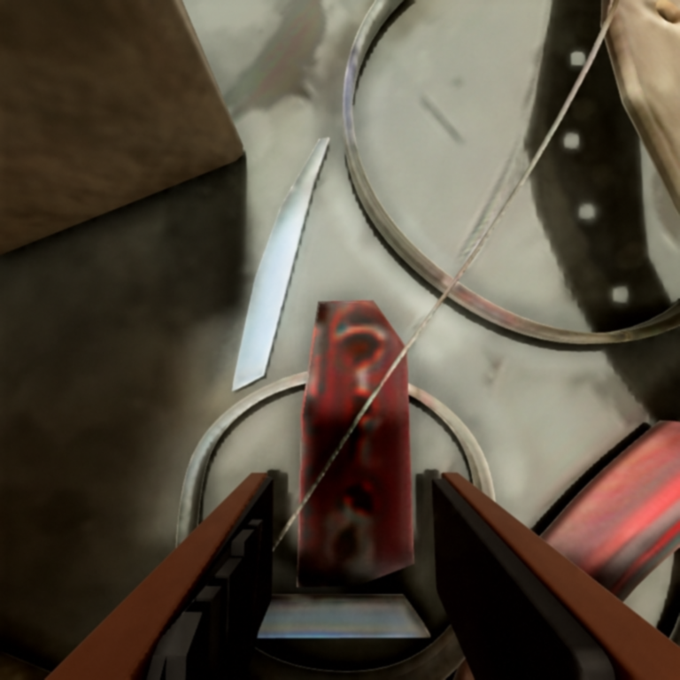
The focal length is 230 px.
* **real distance the dark red strip at column 377, row 497 to the point at column 282, row 192:** 99 mm
* **range to the point at column 226, row 603:** 30 mm
* **viewer distance to the point at column 188, row 4:** 80 mm
* **the dark red strip at column 377, row 497 depth from viewpoint:** 64 mm
